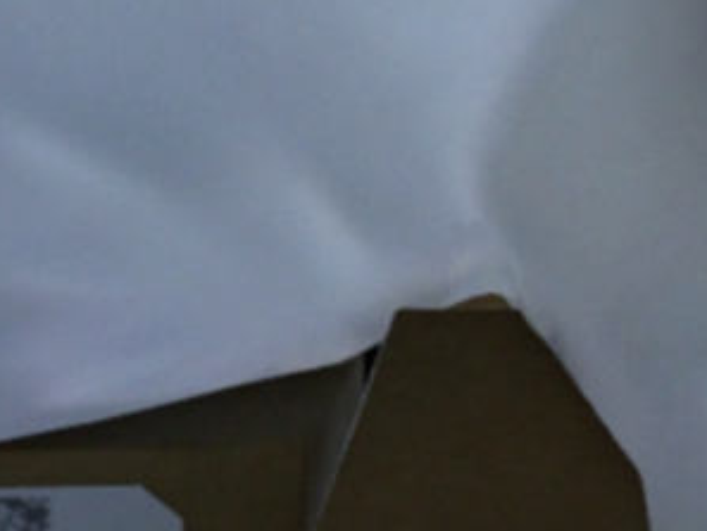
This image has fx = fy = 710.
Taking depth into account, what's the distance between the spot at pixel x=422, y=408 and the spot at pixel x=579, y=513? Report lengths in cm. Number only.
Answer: 4.9
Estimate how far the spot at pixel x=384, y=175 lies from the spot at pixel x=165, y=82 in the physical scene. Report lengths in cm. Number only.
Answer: 6.8
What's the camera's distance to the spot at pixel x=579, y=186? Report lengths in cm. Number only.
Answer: 15.7
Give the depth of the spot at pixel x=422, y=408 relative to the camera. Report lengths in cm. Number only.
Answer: 17.9
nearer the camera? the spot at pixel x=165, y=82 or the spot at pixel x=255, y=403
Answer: spot at pixel x=165, y=82
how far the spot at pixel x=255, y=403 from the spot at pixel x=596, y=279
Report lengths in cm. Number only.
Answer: 9.5
